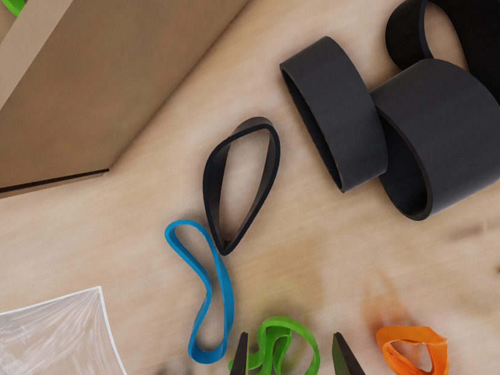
**I'm curious how wide the black rubber band near (314, 72) is. Roughly is fine.**
2 cm

**From end to end, how long is the black rubber band near (314, 72)? Roughly is fine.**
5 cm

**checking depth order, the blue rubber band near (200, 271) or the black rubber band near (314, 72) nearer the camera?**
the black rubber band

**How far from the black rubber band near (314, 72) is the blue rubber band near (200, 271)? Roughly is fine.**
9 cm

